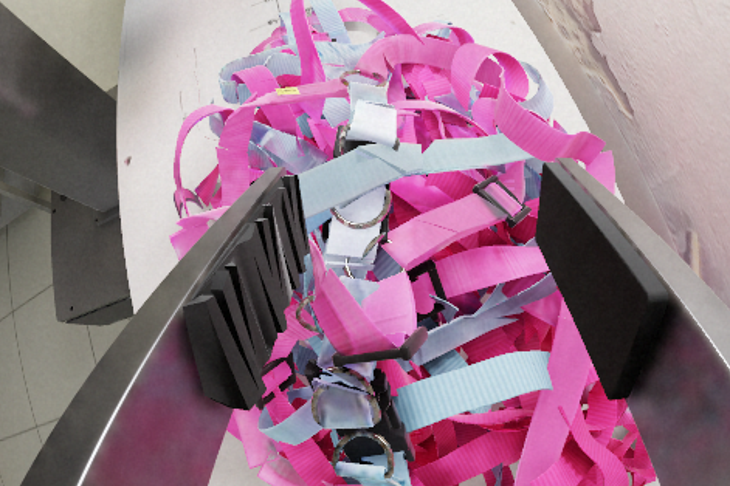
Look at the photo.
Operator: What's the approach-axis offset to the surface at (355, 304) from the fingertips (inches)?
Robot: 0.8 inches
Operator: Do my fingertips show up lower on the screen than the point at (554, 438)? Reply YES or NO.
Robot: NO
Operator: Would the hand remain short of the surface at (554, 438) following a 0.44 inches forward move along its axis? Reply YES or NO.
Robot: YES
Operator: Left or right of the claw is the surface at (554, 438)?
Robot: right
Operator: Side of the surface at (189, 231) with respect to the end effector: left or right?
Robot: left
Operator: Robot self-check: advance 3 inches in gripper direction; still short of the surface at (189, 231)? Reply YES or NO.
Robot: NO
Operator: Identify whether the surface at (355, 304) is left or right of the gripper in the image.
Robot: left
